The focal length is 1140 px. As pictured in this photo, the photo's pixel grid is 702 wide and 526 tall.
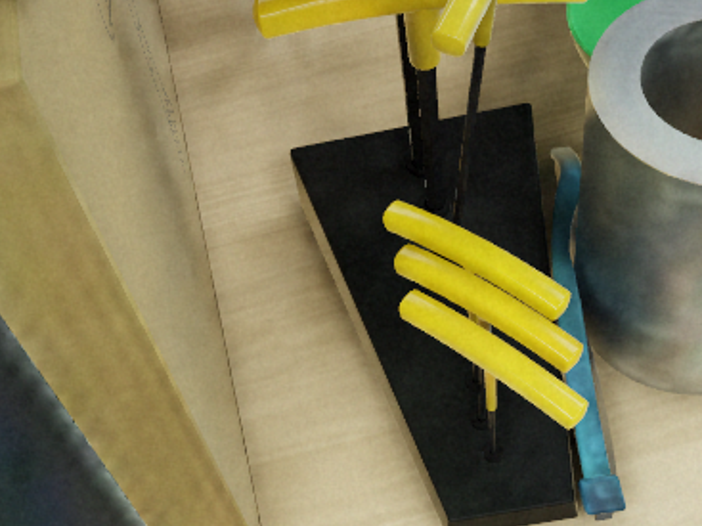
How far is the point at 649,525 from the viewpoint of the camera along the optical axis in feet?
1.632

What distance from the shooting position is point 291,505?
0.519 metres

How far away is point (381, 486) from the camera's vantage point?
0.520 metres

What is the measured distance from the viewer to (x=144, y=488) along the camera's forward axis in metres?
0.410

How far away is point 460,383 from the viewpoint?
0.514 meters

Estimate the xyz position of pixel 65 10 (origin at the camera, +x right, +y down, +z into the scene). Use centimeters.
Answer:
(-8.3, -7.4, 32.7)

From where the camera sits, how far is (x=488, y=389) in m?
0.447

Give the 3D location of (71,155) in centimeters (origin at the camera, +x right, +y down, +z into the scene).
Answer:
(-6.9, -2.6, 27.9)

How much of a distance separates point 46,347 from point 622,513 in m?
0.281

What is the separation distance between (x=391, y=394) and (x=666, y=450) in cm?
12.3

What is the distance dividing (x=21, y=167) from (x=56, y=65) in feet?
0.127

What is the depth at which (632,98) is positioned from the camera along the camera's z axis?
0.426 meters

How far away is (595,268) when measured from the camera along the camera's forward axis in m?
0.493

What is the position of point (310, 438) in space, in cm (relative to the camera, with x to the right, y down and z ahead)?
(-1.9, 8.1, 53.6)

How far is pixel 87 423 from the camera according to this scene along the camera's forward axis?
0.364 meters

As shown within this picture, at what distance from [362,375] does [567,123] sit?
18.4 cm
